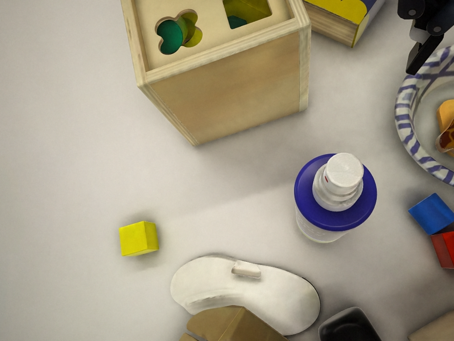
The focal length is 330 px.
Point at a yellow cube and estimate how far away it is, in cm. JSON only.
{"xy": [146, 239], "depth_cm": 34.4}
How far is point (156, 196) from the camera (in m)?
0.385
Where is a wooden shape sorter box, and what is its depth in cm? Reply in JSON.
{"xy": [218, 102], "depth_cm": 31.1}
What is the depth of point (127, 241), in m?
0.346
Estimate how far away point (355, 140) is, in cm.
35.4
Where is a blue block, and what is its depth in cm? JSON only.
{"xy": [433, 211], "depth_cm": 29.5}
